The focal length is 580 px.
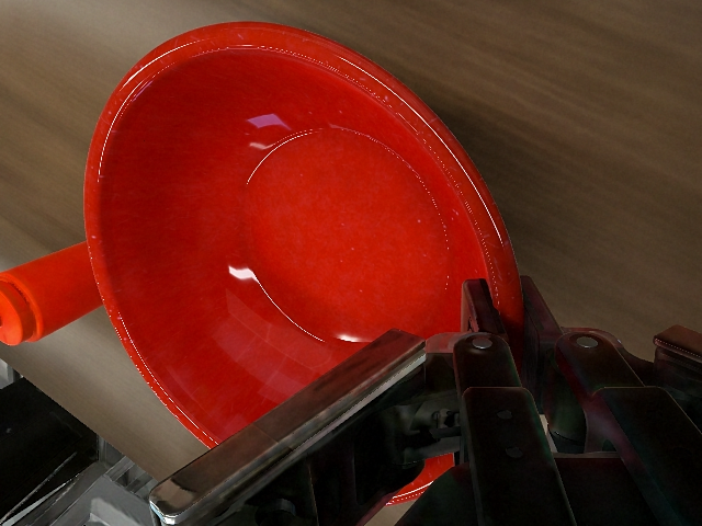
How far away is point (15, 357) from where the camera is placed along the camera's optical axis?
1.519ft

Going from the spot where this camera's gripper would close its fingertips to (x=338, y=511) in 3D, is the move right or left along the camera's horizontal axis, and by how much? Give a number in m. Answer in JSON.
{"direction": "left", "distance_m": 0.044}

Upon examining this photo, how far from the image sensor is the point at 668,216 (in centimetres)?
19.7

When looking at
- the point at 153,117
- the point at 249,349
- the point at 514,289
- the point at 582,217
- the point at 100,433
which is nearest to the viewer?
the point at 514,289

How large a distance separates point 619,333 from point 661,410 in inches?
5.43

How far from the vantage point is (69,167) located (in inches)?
13.49

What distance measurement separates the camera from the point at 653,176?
0.640 ft

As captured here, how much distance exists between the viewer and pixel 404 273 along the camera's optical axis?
0.21 meters

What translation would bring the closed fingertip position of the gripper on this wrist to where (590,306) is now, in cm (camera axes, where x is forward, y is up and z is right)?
(5.4, -0.4, 5.0)

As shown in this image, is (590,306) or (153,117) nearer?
(153,117)

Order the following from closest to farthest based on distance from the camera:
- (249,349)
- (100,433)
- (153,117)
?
(153,117), (249,349), (100,433)

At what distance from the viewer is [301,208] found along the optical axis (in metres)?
0.22

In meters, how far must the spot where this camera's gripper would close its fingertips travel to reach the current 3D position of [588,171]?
0.07

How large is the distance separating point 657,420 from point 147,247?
0.610 ft

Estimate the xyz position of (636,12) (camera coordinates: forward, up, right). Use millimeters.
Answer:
(180, 78, 89)

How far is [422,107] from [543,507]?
9.1 centimetres

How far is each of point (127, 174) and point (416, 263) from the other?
0.350ft

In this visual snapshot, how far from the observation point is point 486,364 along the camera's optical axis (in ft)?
0.38

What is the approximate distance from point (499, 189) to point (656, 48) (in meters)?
0.07

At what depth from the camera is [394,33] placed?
0.721ft

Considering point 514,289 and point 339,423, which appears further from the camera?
point 514,289

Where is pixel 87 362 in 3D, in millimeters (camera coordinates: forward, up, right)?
(413, -71, -189)

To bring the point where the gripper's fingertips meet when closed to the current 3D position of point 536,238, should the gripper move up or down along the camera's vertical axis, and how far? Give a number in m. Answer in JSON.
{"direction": "up", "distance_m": 0.022}

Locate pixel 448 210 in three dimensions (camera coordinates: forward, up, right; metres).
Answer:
(0.190, 0.017, 0.032)

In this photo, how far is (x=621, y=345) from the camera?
0.424ft

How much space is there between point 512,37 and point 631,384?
13.8 cm
